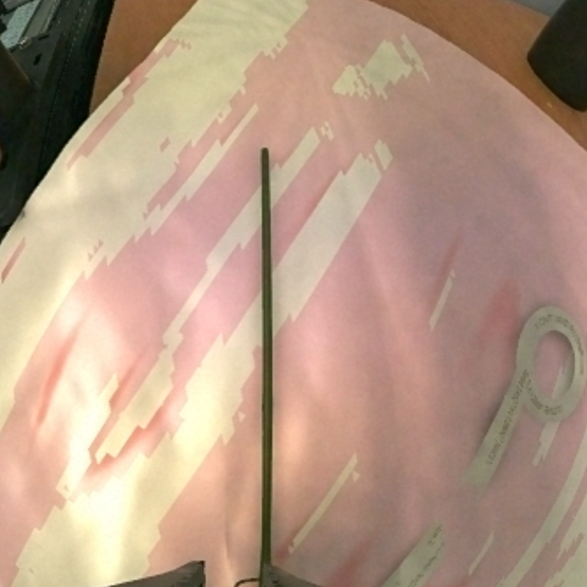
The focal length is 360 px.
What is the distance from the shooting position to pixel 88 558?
13.2 cm

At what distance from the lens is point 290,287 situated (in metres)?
0.190

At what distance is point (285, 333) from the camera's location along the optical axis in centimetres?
18.4

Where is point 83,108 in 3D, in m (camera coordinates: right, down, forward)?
(-0.224, -0.213, 0.314)

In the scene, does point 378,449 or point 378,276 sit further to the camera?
point 378,276

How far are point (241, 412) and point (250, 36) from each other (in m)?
0.249

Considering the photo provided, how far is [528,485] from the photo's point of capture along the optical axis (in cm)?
17.3

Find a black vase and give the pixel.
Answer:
[559, 69]

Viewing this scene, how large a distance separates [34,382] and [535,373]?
11.68 inches

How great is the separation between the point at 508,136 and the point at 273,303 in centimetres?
22.8

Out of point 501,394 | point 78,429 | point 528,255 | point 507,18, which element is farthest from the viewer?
point 507,18

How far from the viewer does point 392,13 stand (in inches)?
9.02

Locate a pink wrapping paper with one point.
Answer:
(76, 338)

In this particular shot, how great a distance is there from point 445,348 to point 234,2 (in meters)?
0.283

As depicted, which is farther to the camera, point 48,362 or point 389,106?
point 389,106

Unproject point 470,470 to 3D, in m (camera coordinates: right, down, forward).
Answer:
(0.104, 0.097, 0.172)

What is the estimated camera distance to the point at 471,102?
0.231 meters

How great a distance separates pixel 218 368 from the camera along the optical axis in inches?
6.94

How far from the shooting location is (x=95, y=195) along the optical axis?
0.185 metres
